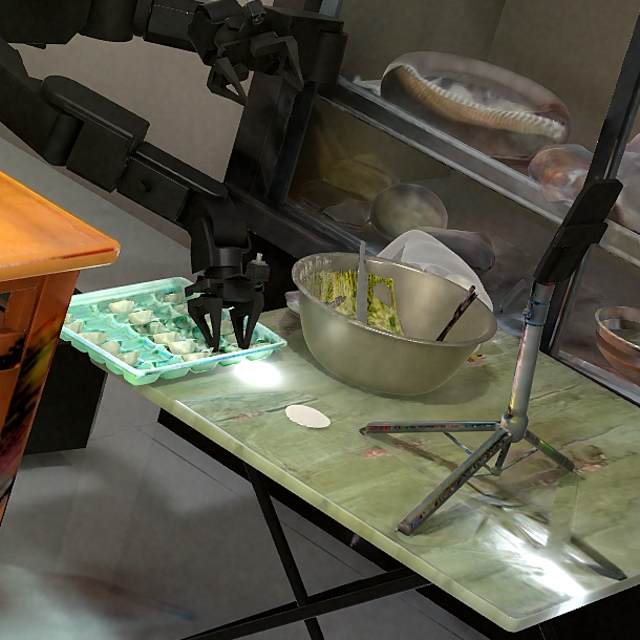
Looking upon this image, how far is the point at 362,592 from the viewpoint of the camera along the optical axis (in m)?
3.451

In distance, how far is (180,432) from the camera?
4.542 meters

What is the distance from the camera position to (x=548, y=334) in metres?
4.043

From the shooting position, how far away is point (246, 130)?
14.282ft

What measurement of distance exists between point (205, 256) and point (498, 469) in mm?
543

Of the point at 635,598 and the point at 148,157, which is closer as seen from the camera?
the point at 148,157

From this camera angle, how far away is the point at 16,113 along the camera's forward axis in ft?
12.050

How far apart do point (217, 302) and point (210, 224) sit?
12.1cm

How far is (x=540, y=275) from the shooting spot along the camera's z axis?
3308 millimetres

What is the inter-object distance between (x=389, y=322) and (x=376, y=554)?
599 mm

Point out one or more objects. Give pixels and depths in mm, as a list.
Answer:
- phone tripod stand (553, 268): 3316 mm
- metal filling spatula (362, 271): 3829 mm
- white dough wrapper (296, 416): 3509 mm

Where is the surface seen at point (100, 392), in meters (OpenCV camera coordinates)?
(-0.378, 0.125, 4.255)

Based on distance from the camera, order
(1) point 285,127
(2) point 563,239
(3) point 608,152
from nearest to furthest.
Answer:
1. (2) point 563,239
2. (3) point 608,152
3. (1) point 285,127

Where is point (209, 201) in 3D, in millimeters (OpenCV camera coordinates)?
(-163, -173, 3640)

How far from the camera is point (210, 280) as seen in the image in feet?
11.728

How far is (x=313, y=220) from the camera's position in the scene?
433.2cm

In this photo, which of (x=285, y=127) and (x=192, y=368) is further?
(x=285, y=127)

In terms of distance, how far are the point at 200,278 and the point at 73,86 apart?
0.843 meters
